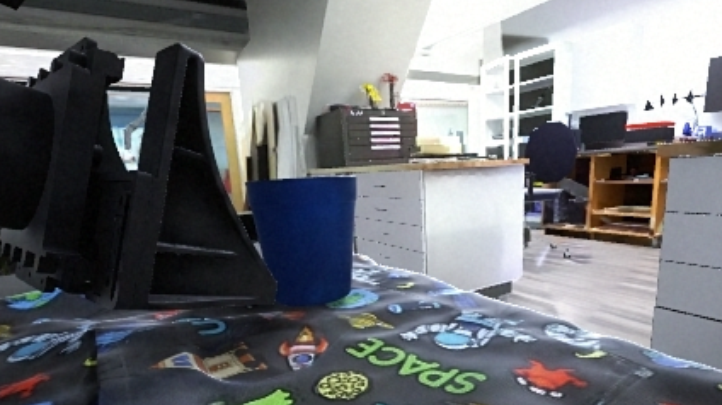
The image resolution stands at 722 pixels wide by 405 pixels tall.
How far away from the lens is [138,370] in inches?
6.58

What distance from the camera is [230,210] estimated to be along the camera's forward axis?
0.19 meters

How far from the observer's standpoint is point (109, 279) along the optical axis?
150 mm

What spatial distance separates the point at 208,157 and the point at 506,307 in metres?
0.18

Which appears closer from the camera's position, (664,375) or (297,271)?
(664,375)

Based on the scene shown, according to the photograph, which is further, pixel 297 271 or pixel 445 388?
pixel 297 271

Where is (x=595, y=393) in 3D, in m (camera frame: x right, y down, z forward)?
(0.085, 0.071, 0.136)

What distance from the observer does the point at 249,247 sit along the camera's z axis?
20.3 centimetres

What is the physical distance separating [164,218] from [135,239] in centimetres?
2.5

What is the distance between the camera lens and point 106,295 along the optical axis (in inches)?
5.89

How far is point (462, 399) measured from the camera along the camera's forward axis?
139mm

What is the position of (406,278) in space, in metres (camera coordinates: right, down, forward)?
(0.036, 0.062, 0.310)

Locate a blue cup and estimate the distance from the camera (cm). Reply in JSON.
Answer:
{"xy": [317, 254], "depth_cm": 26.1}

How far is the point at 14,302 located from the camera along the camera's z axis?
289mm

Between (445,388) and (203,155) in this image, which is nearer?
(445,388)

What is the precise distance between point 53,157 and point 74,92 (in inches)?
0.96

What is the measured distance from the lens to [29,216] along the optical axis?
6.45 inches

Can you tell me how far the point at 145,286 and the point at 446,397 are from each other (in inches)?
4.63
